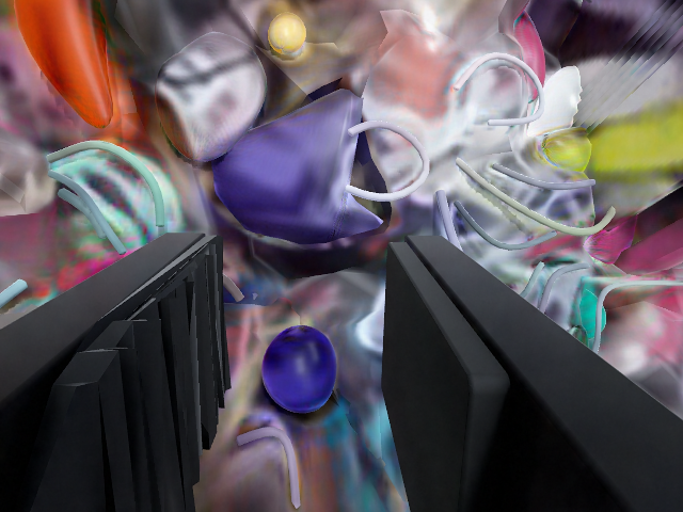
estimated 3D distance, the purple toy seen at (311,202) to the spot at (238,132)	2.6 centimeters.
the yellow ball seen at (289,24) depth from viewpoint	12.6 centimeters.
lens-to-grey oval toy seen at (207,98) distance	11.9 centimeters.
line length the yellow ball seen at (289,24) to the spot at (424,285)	9.9 centimeters.
